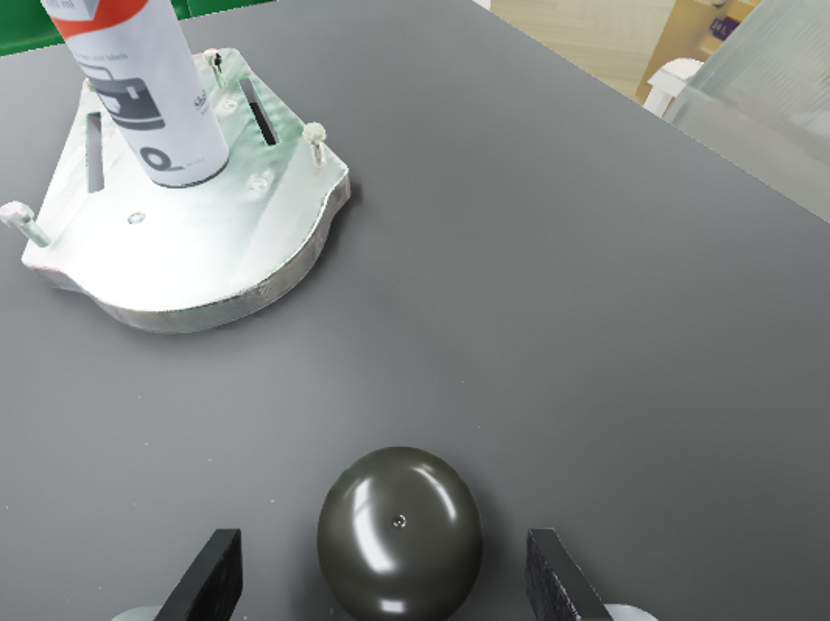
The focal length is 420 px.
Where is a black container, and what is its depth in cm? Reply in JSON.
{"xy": [427, 523], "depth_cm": 11.5}
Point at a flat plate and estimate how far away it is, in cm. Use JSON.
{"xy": [147, 256], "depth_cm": 22.2}
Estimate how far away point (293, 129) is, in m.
0.287
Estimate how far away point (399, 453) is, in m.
0.131
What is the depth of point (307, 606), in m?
0.148
